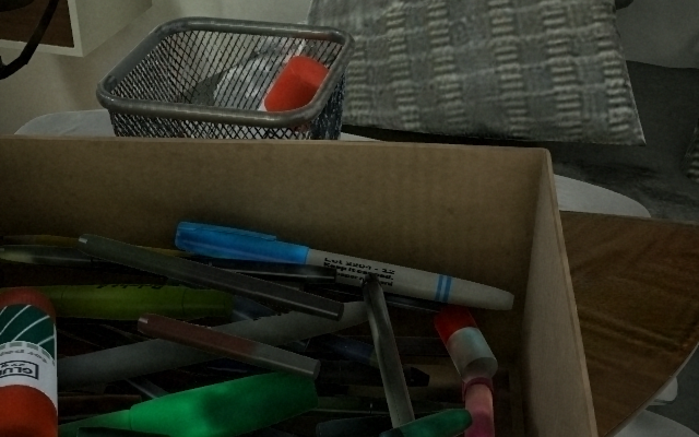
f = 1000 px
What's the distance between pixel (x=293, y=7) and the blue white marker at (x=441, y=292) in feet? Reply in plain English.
About 5.8 feet.
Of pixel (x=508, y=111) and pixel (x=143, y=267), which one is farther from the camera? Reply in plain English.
Pixel (x=508, y=111) is further away.
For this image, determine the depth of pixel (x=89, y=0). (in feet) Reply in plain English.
I'd estimate 6.5 feet.
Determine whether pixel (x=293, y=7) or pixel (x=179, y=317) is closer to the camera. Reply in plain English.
It looks like pixel (x=179, y=317) is nearer.
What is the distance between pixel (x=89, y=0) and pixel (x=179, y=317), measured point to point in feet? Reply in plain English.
Approximately 5.6 feet.
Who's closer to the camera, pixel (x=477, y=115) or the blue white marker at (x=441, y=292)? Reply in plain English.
That's the blue white marker at (x=441, y=292).
